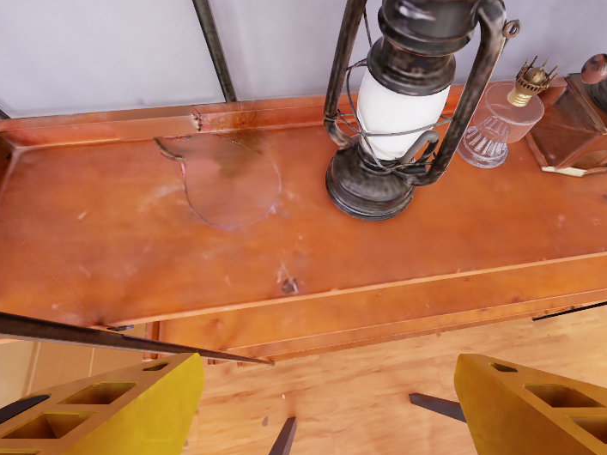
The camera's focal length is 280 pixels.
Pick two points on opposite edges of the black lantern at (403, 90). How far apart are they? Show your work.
Actual span: about 13.0 cm
Edge pixels: (330, 74), (477, 107)
Span in the image = sqrt((477 - 330)^2 + (107 - 74)^2) = 151 px
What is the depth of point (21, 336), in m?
0.206
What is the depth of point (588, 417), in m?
0.057
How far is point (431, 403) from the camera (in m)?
1.179
